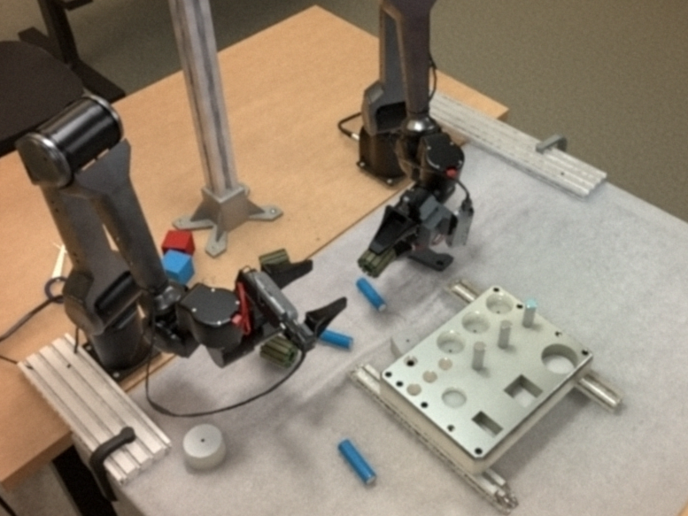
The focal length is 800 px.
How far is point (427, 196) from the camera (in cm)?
121.0
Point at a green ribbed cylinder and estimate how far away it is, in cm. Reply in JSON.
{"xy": [372, 262], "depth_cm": 114.7}
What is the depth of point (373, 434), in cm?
109.3
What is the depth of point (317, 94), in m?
1.673
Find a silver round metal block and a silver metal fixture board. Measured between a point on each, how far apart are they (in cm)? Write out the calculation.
Silver round metal block: at (197, 450), depth ≈ 103.6 cm
Silver metal fixture board: at (521, 373), depth ≈ 109.0 cm
Difference across the image ≈ 43.4 cm
Depth difference = 109.0 - 103.6 = 5.4 cm
Distance = √(difference across the image² + depth difference²) = √(43.4² + 5.4²) = 43.7 cm
